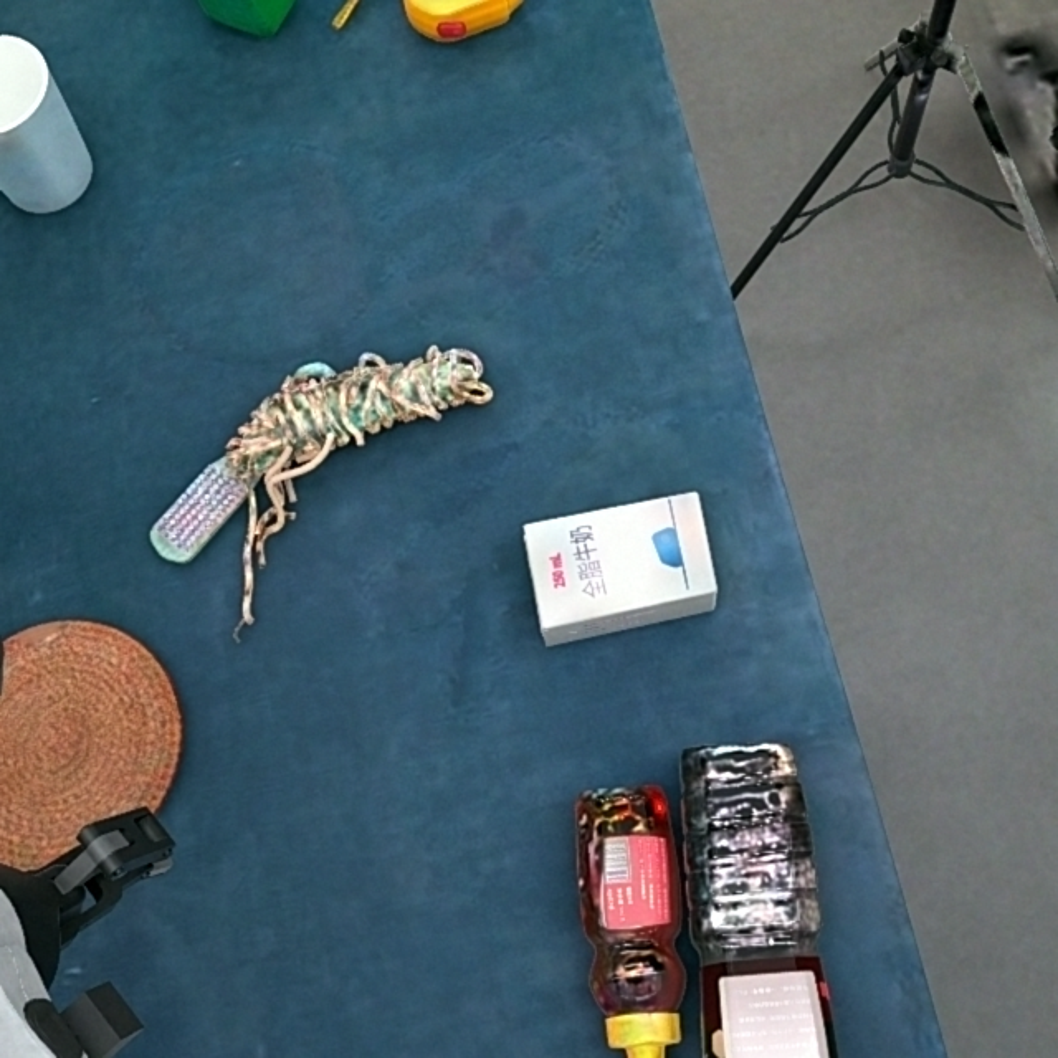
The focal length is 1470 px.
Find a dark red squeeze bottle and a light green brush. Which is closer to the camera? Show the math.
Dark red squeeze bottle: at (637, 886), depth ~ 79.5 cm
Light green brush: at (179, 526), depth ~ 93.6 cm
Compare the depths: 79.5 < 93.6
Closer: dark red squeeze bottle
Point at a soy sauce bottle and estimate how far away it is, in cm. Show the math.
Position in the image: (748, 906)
Endpoints: (689, 910), (816, 896)
Span in the image = sqrt((816 - 689)**2 + (910 - 896)**2) = 128 px
True span ~ 6.8 cm
Distance from the camera = focal length * true span / span in the image = 1470 * 6.8 / 128 = 78.1 cm
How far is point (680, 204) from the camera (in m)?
1.002
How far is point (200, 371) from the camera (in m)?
0.987
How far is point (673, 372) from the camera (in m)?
0.959
